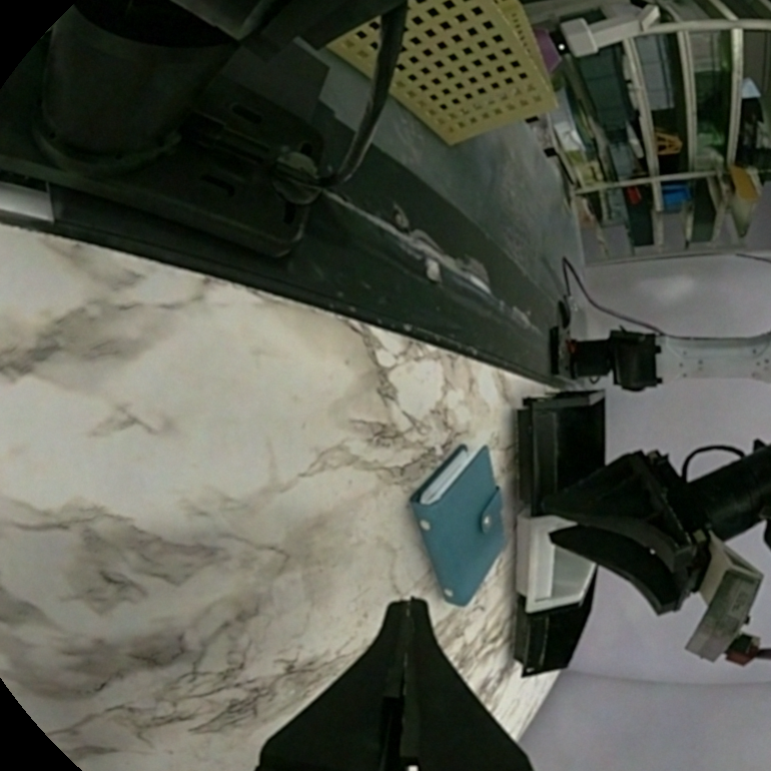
Move the jaws to point at the pale yellow basket at column 407, row 90: how far each way in mm? Use signs: + is right and down.
[-10, -323]

Move the jaws to point at the blue card holder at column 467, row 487: how far each way in mm? Positive means right and down.
[+34, -26]

Move the jaws to point at the black bin at column 551, row 637: how far each way in mm? Positive means right and down.
[+183, +257]

Move the jaws to point at point column 330, row 380: how far each way in mm? Use signs: + is right and down.
[-42, -95]

Move the jaws to point at point column 263, row 232: how far each way in mm? Use signs: + is right and down.
[-60, -151]

find the forward offset of the blue card holder from the fingertips along the approach axis
Use mm.
131

